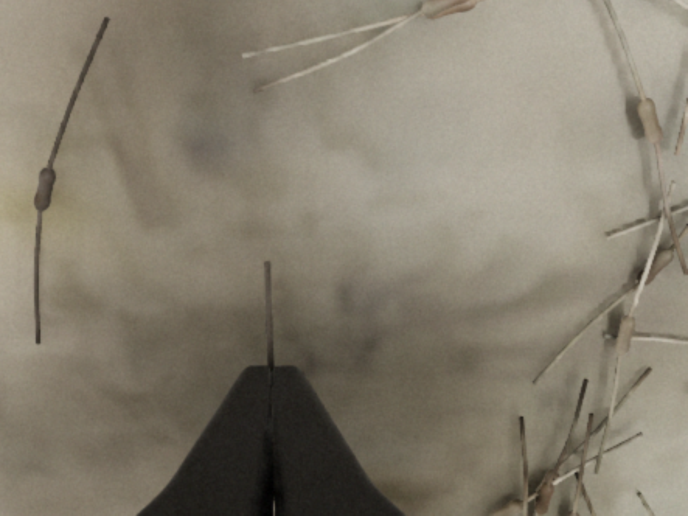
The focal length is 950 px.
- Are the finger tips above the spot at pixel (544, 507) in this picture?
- yes
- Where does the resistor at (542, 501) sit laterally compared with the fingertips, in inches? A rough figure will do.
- right 2 in
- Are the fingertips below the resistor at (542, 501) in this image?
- no
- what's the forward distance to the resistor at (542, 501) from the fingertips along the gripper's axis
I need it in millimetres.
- 30 mm
